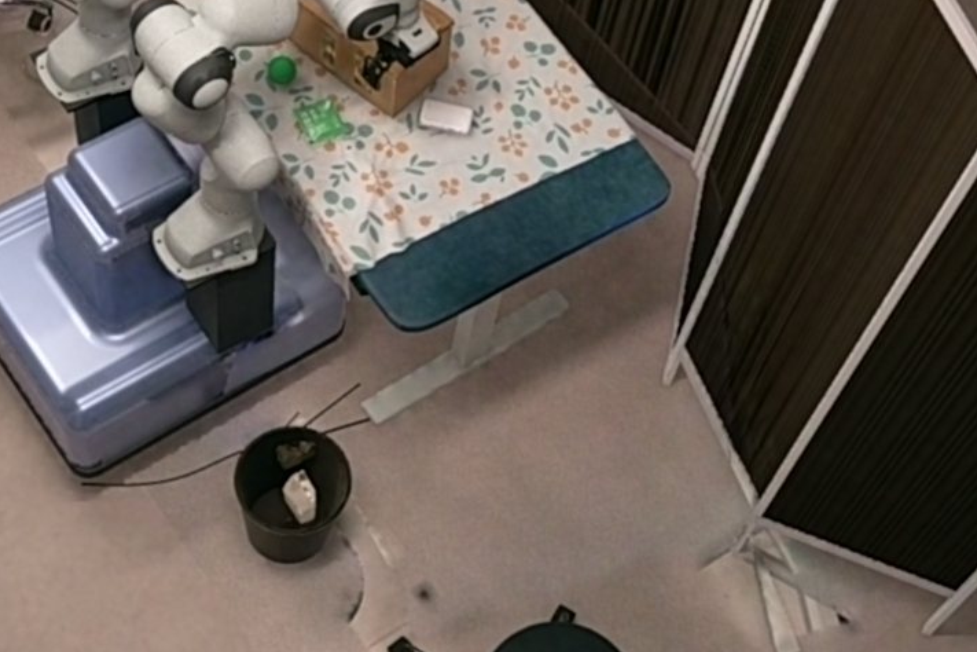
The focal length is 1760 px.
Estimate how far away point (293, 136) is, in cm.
372.1
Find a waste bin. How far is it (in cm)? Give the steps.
Location: (283, 473)
Endpoints: (236, 465), (337, 518)
Apparent size = sqrt((337 - 236)^2 + (518 - 465)^2) = 114 px
Actual size ≈ 25.3 cm
Distance from the camera = focal length * actual size / apparent size = 1760 * 25.3 / 114 = 390.6 cm
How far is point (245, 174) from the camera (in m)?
3.224
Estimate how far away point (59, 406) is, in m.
3.767
